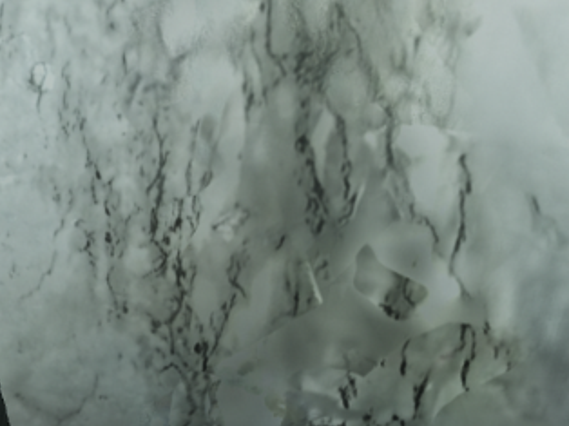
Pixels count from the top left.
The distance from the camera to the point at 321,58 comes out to 25 cm.
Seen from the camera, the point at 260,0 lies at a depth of 24 cm.
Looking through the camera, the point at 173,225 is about 26 cm away.
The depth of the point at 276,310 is 27 cm.
